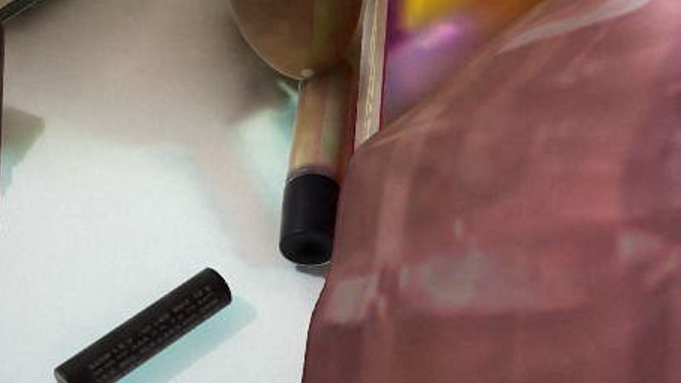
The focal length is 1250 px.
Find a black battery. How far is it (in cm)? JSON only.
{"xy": [212, 298], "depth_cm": 28.6}
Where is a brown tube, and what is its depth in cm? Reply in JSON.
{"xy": [309, 143], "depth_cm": 30.8}
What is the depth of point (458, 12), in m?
0.20
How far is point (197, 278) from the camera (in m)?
0.29
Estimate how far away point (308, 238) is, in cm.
29.3
